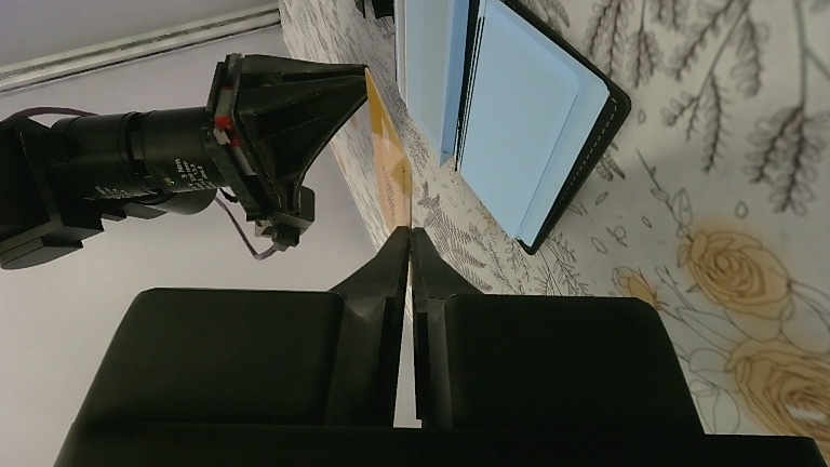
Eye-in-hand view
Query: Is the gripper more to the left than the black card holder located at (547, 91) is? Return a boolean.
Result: True
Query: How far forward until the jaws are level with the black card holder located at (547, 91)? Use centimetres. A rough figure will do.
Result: About 4cm.
